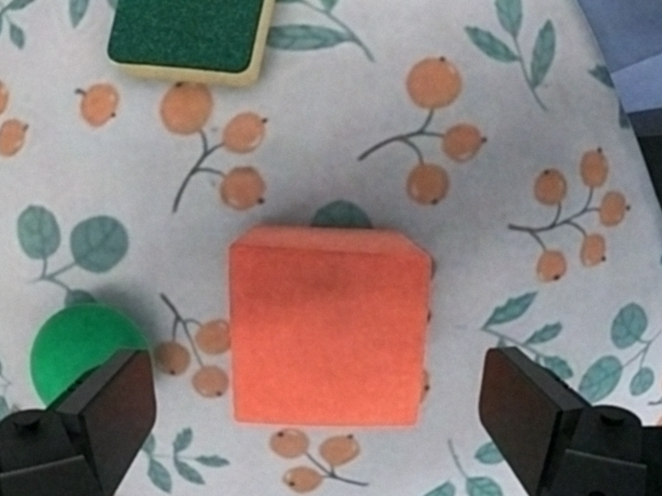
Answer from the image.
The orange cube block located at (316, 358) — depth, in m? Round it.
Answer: 0.16 m.
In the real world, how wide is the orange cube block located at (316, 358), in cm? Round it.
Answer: 7 cm.
